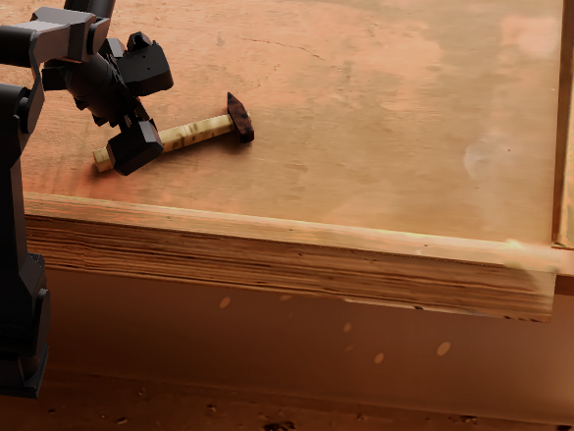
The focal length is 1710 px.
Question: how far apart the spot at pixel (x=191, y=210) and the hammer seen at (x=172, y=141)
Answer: 10 centimeters

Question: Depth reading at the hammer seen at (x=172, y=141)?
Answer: 214 centimeters

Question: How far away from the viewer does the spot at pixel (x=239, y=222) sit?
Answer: 209 centimeters

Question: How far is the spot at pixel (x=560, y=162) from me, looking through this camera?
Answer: 214 centimeters

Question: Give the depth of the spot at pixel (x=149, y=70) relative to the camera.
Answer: 202 centimeters

